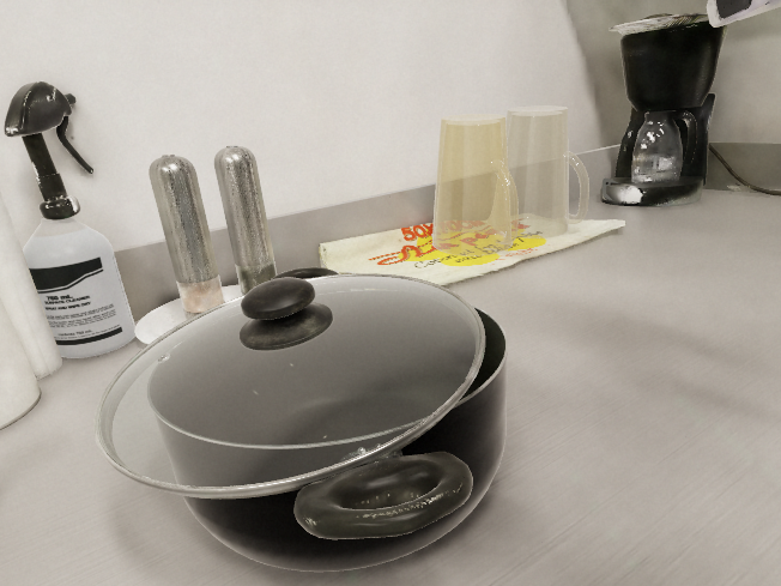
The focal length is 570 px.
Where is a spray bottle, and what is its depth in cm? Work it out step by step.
Pixel: (72, 277)
Edges: (57, 220), (102, 353)
Size in the image = √((102 − 57)² + (353 − 220)²) = 140 px
Actual size ≈ 16.0 cm
Distance from the camera = focal length × actual size ÷ size in the image = 570 × 16.0 ÷ 140 = 65.1 cm
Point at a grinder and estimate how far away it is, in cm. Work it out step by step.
Pixel: (240, 210)
Edges: (231, 145), (255, 264)
Size in the image = √((255 − 231)² + (264 − 145)²) = 121 px
Actual size ≈ 14.4 cm
Distance from the camera = focal length × actual size ÷ size in the image = 570 × 14.4 ÷ 121 = 67.8 cm
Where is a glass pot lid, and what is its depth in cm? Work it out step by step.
Pixel: (272, 373)
Edges: (100, 451), (479, 314)
Size in the image = √((479 − 100)² + (451 − 314)²) = 403 px
Actual size ≈ 23.2 cm
Distance from the camera = focal length × actual size ÷ size in the image = 570 × 23.2 ÷ 403 = 32.8 cm
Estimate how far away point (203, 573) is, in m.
0.351
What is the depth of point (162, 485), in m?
0.270
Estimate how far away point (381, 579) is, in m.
0.335
